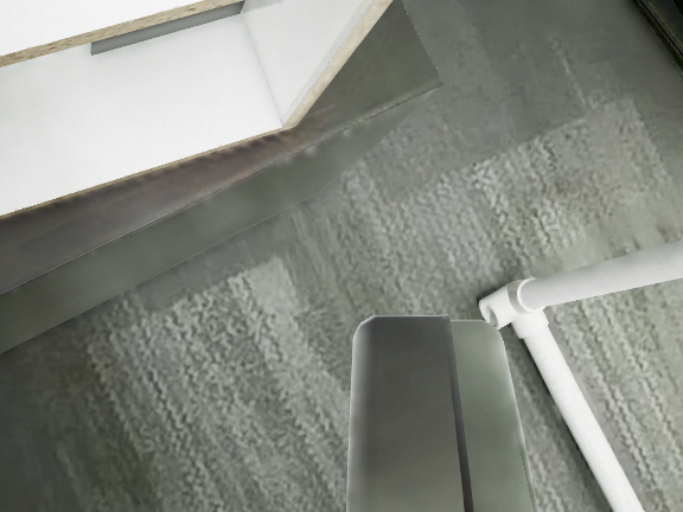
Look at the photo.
Check which of the spot at pixel 331,270 and the spot at pixel 280,140 is farther from the camera.
The spot at pixel 331,270.
What's the distance from my viewpoint to the spot at pixel 637,368?
50.3 inches.
Find out if the spot at pixel 561,8 is farther than 30 inches from the camera
(yes/no)
Yes.
Next: the spot at pixel 464,159 or the spot at pixel 339,26, which is closer to the camera?
The spot at pixel 339,26.
What's the camera depth reading for the spot at pixel 288,388?
46.1 inches.
how far away is the spot at pixel 464,159 from the spot at pixel 331,270
8.6 inches.
